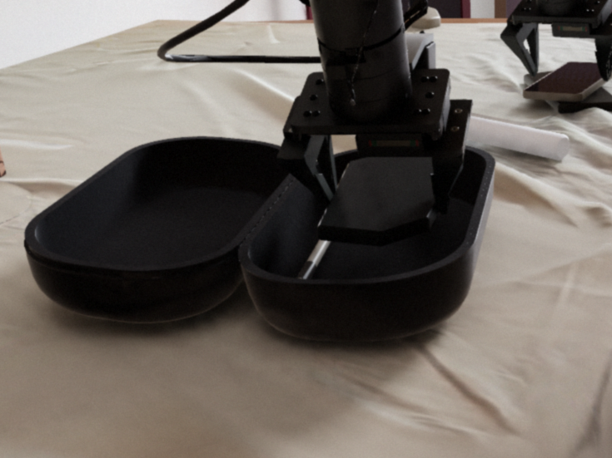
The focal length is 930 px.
Looking through the camera, the white paper roll seen at (505, 140) is about 96.9 centimeters away.
The black smartphone seen at (580, 75) has a depth from the camera of 116.7 centimeters.
The camera is separated from the flat black slab seen at (609, 101) by 108.1 centimeters.
From the viewpoint of this photo, point (377, 7) is 56.4 centimeters away.
In camera coordinates, point (287, 143) has a depth of 66.4 centimeters.
